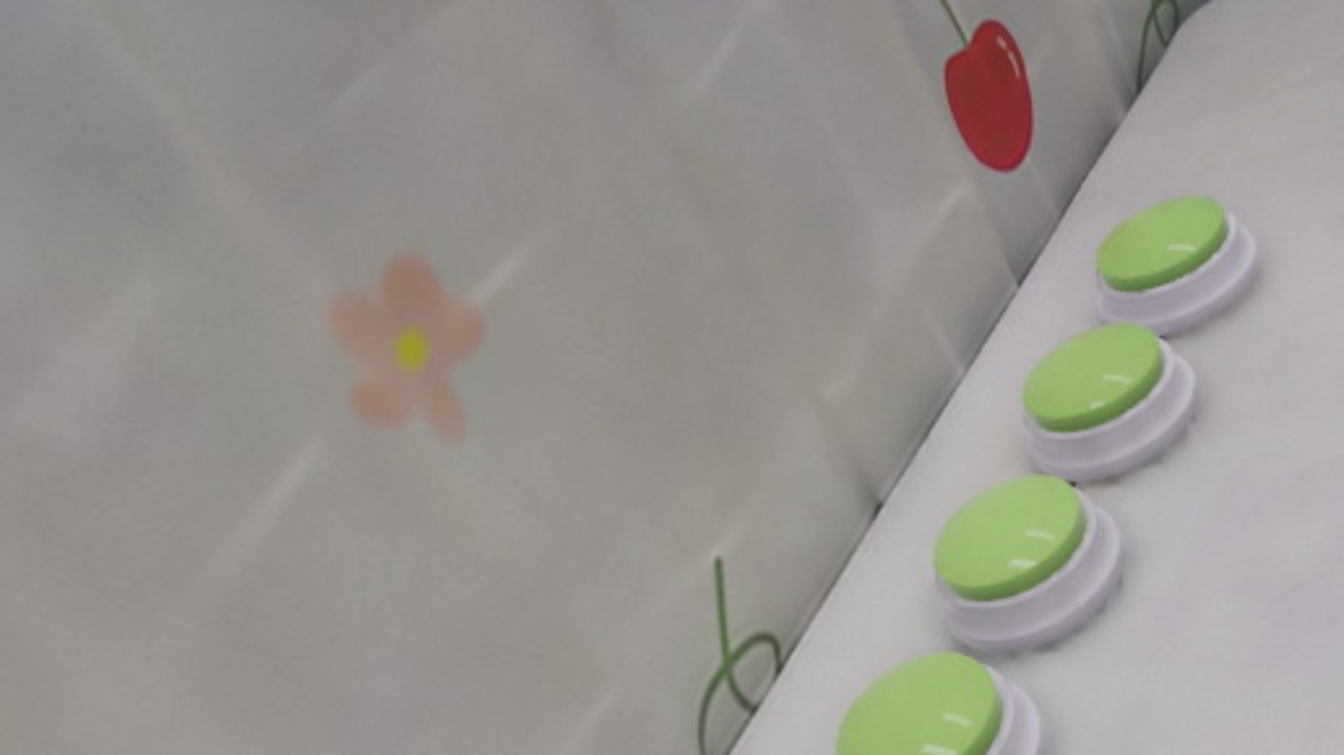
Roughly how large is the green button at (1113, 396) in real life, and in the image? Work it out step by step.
True span ≈ 8.5 cm
Opposite edges: (1026, 440), (1185, 361)
Span in the image = √((1185 − 1026)² + (440 − 361)²) = 178 px
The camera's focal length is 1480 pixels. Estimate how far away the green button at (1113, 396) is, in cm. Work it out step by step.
Distance from the camera = focal length × true span ÷ span in the image = 1480 × 8.5 ÷ 178 = 70.7 cm
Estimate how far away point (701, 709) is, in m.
0.69
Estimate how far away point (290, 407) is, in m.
0.53
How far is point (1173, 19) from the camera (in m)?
1.06
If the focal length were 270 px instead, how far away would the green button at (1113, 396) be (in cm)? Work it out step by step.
Distance from the camera = focal length × true span ÷ span in the image = 270 × 8.5 ÷ 178 = 12.9 cm
